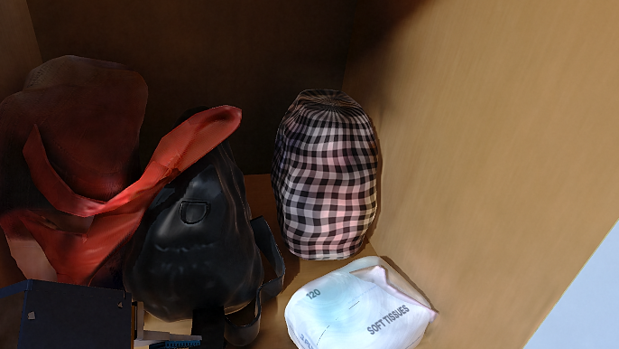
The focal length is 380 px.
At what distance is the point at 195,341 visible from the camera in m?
0.326

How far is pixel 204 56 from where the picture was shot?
57.5cm

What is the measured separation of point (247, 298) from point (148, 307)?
0.353 ft

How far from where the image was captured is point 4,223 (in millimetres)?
331

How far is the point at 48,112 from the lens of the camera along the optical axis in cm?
35.1

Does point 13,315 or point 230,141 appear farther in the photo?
point 230,141

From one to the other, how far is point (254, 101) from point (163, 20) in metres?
0.180

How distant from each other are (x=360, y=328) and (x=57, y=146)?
1.092 ft

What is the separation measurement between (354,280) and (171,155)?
0.797 feet

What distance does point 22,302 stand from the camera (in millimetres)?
192

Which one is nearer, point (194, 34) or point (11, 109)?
point (11, 109)

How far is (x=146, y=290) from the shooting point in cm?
37.4

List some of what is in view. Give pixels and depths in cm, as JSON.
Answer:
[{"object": "red bag", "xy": [70, 215], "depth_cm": 34.1}, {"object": "white tissue pack", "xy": [347, 322], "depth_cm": 38.4}, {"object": "plaid bag", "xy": [341, 152], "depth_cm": 48.0}]

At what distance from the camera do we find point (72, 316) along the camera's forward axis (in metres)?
0.213

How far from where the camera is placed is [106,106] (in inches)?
15.01

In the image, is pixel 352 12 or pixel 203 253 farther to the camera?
pixel 352 12

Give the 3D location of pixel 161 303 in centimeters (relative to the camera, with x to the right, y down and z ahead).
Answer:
(-15.3, 13.3, 38.4)

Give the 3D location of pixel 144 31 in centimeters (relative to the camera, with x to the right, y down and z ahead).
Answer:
(-23.4, -20.2, 53.3)
